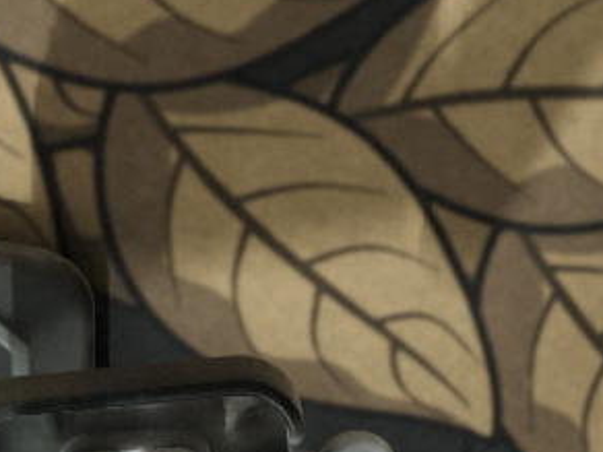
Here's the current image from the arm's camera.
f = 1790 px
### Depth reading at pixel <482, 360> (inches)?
About 8.3in.

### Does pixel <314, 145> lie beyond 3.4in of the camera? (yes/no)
Yes.

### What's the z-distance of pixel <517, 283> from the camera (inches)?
About 8.2in.

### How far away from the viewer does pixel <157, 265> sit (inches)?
About 8.0in.

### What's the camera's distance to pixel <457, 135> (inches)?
About 8.0in.

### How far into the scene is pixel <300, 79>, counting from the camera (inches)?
About 7.8in.

